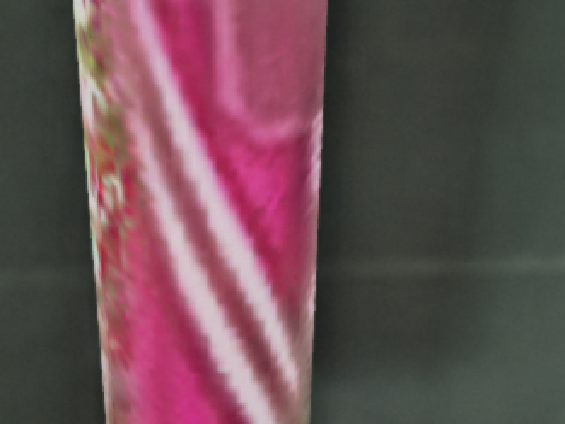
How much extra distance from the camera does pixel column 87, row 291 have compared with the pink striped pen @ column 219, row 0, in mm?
25 mm
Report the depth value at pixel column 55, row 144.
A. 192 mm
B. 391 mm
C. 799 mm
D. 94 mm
D
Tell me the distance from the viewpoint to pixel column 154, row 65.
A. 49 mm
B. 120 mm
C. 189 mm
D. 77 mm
D
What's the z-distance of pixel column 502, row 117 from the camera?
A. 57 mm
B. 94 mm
B
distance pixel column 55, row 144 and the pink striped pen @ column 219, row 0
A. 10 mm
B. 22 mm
B
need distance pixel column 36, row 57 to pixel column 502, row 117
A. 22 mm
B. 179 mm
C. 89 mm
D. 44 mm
A
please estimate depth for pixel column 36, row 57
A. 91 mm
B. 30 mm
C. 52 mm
A
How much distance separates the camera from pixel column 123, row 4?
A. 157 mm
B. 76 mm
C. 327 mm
B
